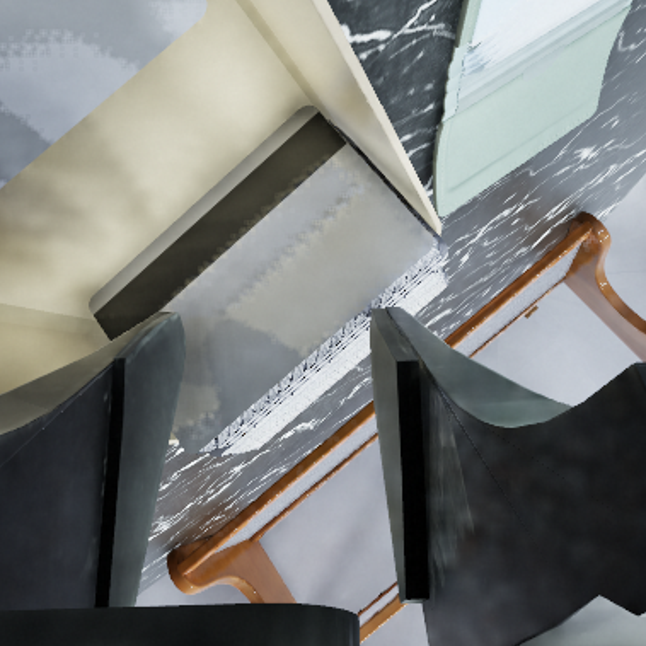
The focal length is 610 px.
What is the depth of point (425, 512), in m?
0.11
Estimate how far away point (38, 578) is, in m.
0.08
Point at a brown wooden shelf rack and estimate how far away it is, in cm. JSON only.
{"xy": [258, 580], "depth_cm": 64.1}
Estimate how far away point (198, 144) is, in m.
0.15
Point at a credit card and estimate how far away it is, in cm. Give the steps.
Location: (299, 276)
Endpoints: (190, 207), (315, 351)
Apparent span = sqrt((315 - 190)^2 + (351 - 207)^2) = 191 px
Actual span ≈ 5.4 cm
Distance = focal length * actual span / apparent span = 610 * 5.4 / 191 = 17.2 cm
